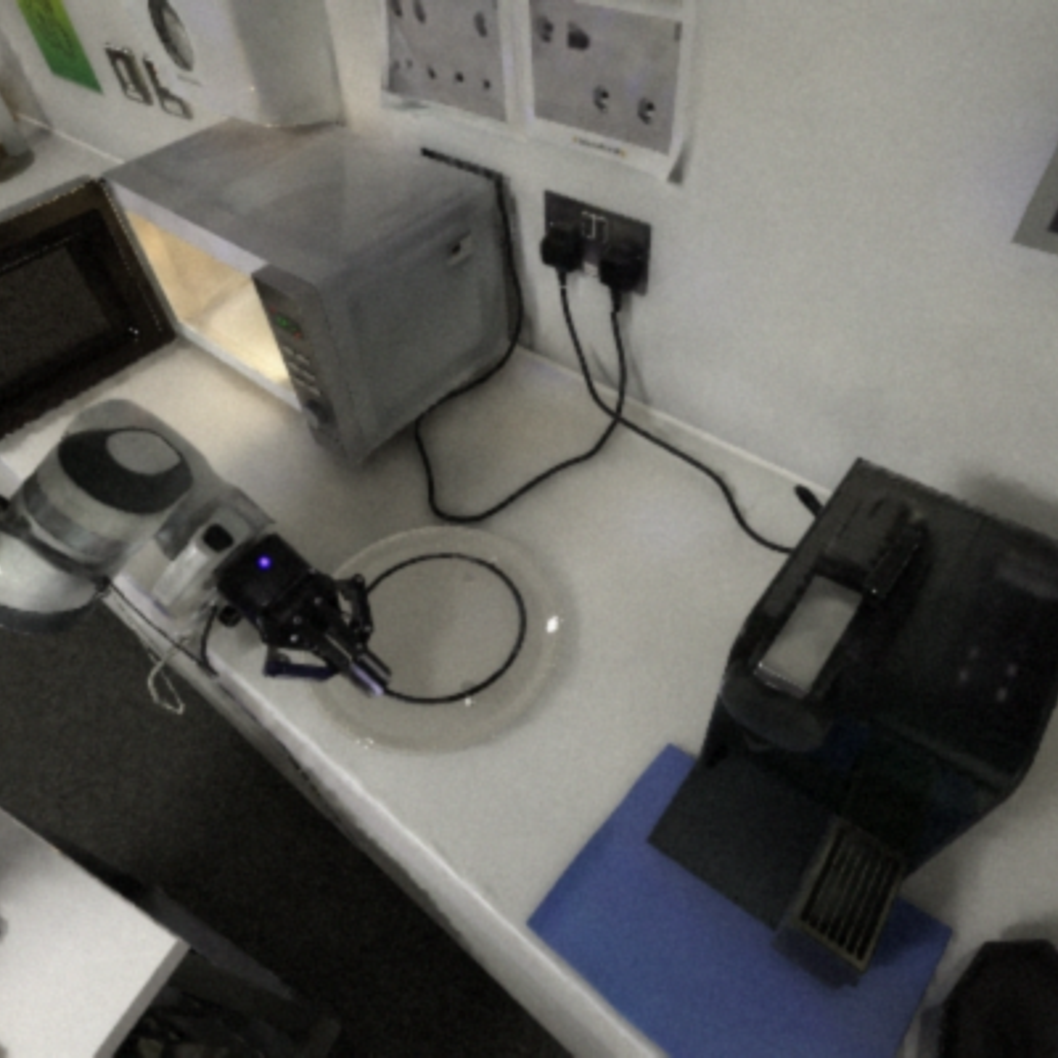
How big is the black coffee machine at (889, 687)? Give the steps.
True size ≈ 35.0 cm
Edges: (774, 949), (971, 505)
Apparent size = √((971 − 774)² + (949 − 505)²) = 486 px
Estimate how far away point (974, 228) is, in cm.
58.5
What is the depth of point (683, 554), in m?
0.812
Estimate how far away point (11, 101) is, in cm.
171.5
